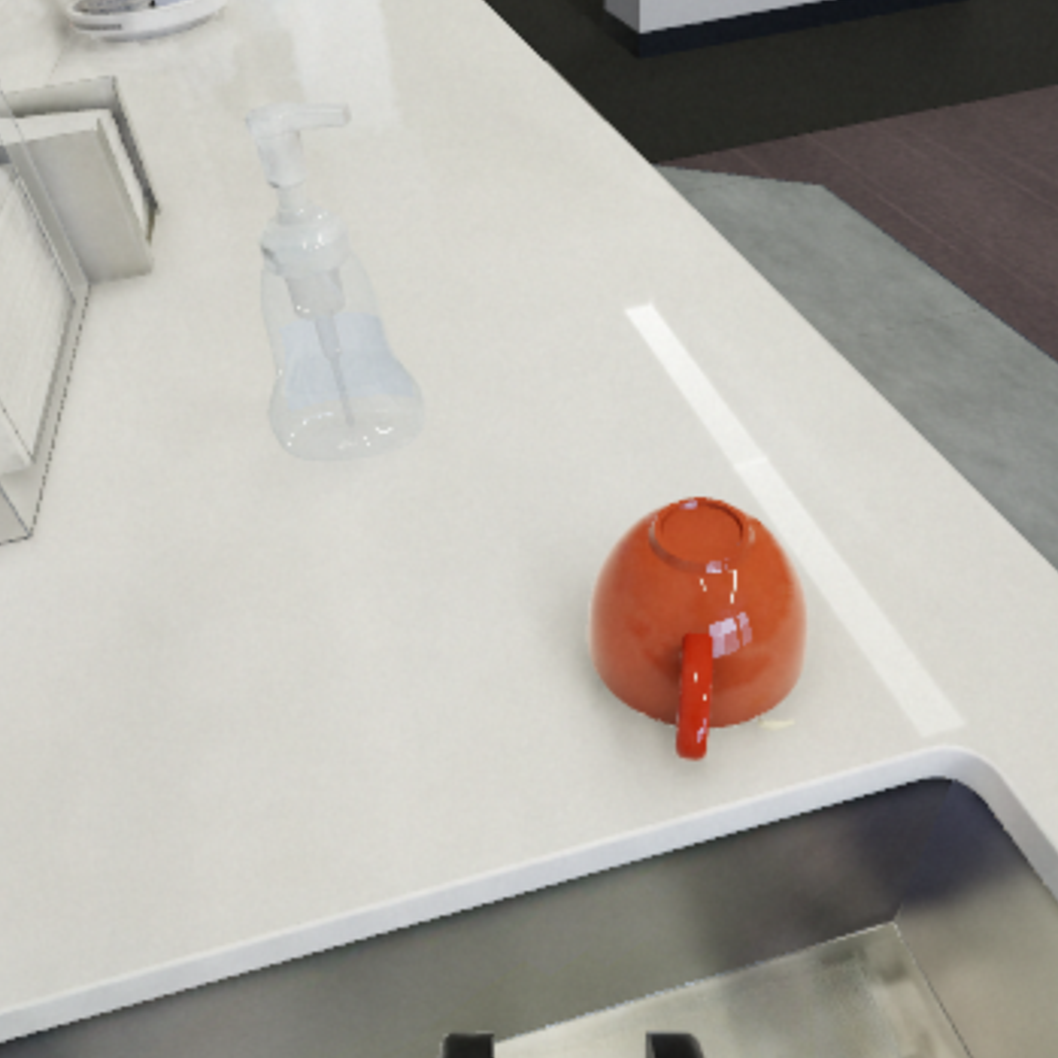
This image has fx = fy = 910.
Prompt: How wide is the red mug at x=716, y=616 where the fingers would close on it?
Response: 9.1 cm.

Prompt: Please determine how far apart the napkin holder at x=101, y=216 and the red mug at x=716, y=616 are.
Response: 57.8 cm.

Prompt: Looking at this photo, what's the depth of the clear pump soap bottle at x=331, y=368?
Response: 47.5 cm.

